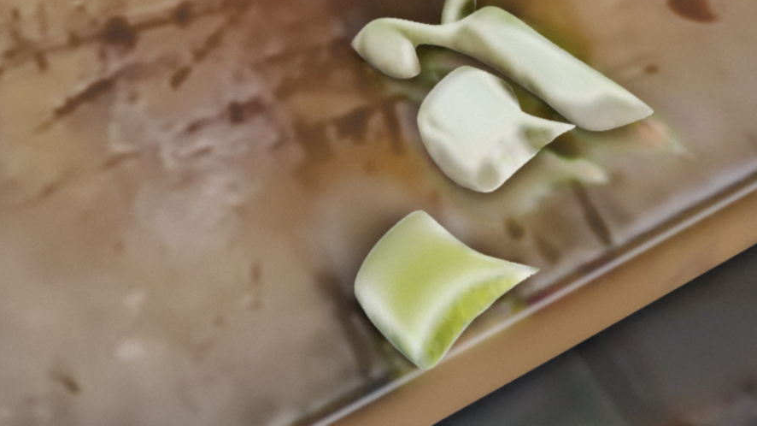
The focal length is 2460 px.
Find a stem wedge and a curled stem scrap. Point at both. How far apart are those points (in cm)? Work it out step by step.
Stem wedge: pixel (425, 272), depth ≈ 47.7 cm
Curled stem scrap: pixel (565, 76), depth ≈ 50.4 cm
Difference across the image ≈ 4.8 cm
Depth difference = 50.4 - 47.7 = 2.7 cm
Total distance = sqrt(difference across the image^2 + depth difference^2) = sqrt(4.8^2 + 2.7^2) = 5.5 cm
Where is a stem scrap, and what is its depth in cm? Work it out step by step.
Position in the image: (461, 126)
Edges: (425, 97), (527, 161)
Apparent size = sqrt((527 - 425)^2 + (161 - 97)^2) = 120 px
True size ≈ 2.5 cm
Distance = focal length * true size / apparent size = 2460 * 2.5 / 120 = 51.2 cm
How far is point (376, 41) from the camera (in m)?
0.515
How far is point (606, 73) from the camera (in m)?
0.513
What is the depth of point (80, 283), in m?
0.487
